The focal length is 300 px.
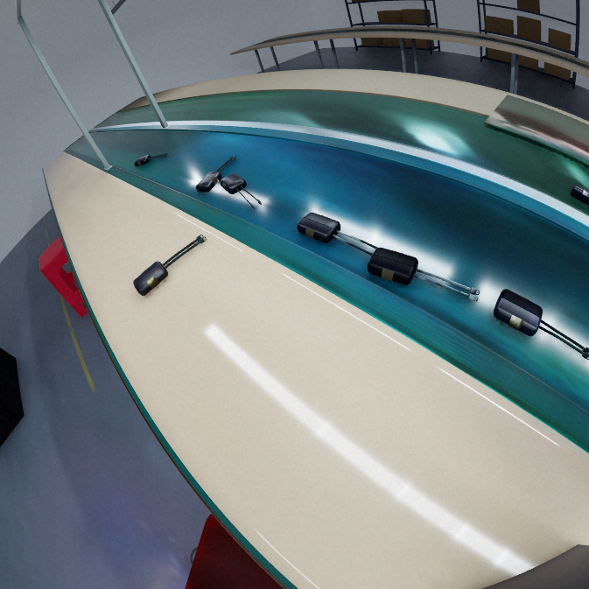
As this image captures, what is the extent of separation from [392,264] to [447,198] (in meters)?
0.282

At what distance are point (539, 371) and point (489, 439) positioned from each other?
0.489 feet

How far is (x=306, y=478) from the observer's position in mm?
364

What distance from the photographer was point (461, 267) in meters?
0.519

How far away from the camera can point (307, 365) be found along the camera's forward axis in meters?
0.469

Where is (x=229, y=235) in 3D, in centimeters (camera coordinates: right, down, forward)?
(-15.7, -14.3, 71.8)

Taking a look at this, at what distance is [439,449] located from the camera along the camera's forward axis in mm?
343

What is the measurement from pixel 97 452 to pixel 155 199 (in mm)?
1373

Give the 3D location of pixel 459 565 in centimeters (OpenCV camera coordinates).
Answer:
(21.8, 34.3, 23.6)

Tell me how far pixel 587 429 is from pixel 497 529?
0.210 metres

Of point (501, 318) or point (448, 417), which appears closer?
point (448, 417)

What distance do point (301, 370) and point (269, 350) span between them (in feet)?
0.222

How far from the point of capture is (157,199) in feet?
3.155

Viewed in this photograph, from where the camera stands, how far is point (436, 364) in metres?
0.417

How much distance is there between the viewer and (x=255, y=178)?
87.9cm

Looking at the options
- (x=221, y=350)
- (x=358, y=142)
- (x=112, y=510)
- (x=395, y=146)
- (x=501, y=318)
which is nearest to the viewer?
(x=501, y=318)

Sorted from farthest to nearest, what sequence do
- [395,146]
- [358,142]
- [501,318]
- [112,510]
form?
[112,510], [358,142], [395,146], [501,318]

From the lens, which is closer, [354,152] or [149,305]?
[149,305]

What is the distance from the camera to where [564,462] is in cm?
26.5

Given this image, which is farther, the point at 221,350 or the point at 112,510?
the point at 112,510

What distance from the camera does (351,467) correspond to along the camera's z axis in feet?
1.181

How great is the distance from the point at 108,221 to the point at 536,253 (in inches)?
51.78

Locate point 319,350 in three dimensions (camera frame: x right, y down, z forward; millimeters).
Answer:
(40, 90, 481)
